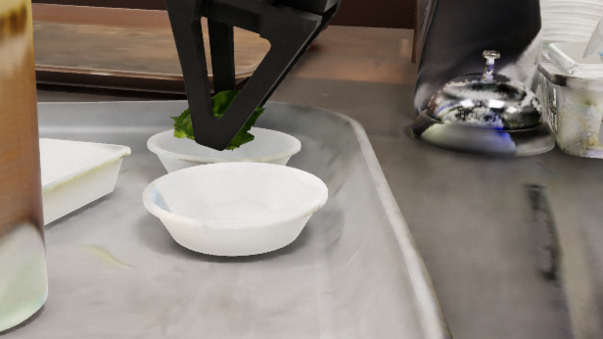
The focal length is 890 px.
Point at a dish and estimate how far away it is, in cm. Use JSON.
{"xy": [223, 196], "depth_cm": 38.7}
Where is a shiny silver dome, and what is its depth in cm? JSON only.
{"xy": [497, 109], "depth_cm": 49.4}
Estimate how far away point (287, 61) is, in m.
0.377
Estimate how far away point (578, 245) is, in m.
0.365
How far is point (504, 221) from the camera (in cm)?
39.1
